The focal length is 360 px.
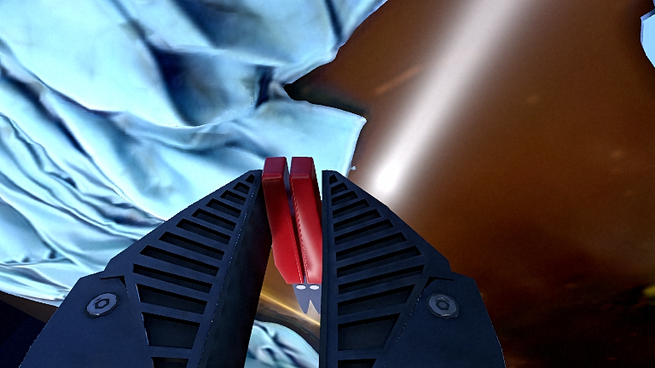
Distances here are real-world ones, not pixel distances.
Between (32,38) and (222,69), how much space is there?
90mm

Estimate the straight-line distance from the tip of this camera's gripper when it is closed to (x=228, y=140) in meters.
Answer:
0.17

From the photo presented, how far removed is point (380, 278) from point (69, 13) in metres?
0.18

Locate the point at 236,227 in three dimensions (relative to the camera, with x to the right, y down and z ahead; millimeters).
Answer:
(-21, 10, 81)

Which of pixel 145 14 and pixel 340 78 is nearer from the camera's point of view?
pixel 145 14

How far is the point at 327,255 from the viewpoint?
0.243 ft

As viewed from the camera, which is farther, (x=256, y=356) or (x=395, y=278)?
(x=256, y=356)

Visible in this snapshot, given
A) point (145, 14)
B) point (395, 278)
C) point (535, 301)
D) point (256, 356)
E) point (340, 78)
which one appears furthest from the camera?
point (256, 356)

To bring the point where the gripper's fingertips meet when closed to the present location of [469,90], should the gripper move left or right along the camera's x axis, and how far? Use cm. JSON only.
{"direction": "right", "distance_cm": 9.1}

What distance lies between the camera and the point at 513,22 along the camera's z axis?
0.568 ft

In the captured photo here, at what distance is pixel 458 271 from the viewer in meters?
0.32

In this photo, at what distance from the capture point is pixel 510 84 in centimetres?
19.4

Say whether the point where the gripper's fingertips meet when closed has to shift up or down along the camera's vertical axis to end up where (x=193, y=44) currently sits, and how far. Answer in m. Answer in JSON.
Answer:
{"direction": "up", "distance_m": 0.073}

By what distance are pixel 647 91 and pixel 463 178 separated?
10.5cm

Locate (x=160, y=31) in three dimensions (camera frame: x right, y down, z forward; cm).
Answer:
(-7.7, -7.1, 16.7)

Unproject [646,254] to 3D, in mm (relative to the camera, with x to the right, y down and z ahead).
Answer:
(212, 47, 238)

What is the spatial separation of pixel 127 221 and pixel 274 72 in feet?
0.81

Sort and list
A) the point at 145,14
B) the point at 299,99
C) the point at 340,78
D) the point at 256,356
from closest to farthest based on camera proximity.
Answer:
the point at 145,14, the point at 340,78, the point at 299,99, the point at 256,356

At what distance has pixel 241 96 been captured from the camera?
206mm

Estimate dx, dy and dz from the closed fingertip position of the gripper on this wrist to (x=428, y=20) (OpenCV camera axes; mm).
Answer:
(62, -93, 78)

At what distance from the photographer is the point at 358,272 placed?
70 mm

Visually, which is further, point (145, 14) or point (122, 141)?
point (122, 141)

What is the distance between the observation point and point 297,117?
23.6 cm

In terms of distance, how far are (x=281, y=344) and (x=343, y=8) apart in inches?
21.10

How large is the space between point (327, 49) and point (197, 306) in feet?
0.51

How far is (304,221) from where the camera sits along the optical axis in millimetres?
109

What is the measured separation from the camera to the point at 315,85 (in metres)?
0.24
